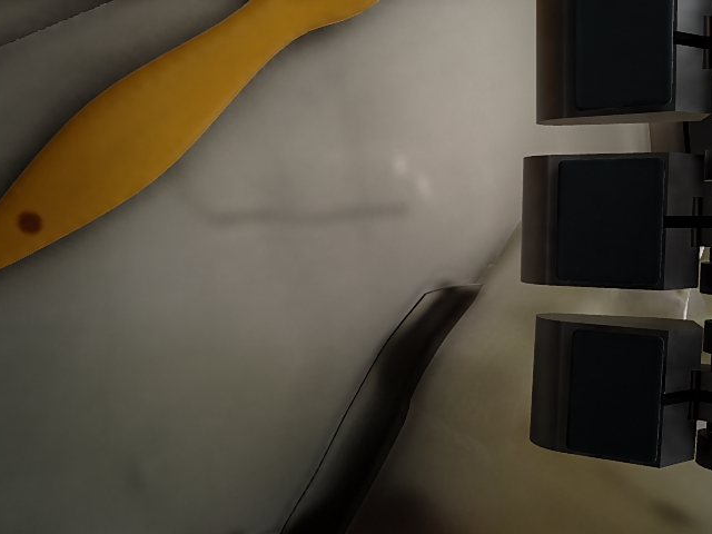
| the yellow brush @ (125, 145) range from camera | 14.8 cm |
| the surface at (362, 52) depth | 18.8 cm |
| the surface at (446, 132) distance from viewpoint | 21.1 cm |
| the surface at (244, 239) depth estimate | 18.1 cm |
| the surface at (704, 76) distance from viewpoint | 12.5 cm |
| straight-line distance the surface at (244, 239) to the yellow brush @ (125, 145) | 4.2 cm |
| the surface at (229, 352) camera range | 18.5 cm |
